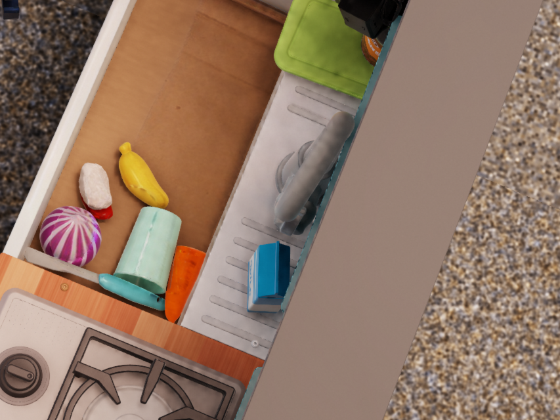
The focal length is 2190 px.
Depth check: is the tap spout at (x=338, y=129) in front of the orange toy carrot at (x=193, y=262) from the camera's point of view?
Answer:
yes
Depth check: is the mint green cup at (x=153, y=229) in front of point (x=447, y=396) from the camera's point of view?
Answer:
yes
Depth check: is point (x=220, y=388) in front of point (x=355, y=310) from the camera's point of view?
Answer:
no
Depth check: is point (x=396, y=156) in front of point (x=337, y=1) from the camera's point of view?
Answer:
yes
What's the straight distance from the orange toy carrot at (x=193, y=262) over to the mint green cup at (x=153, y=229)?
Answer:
0.04 meters
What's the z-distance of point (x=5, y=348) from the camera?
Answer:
1.79 meters
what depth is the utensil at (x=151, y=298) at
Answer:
1.90 meters
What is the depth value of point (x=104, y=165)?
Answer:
1.94 meters
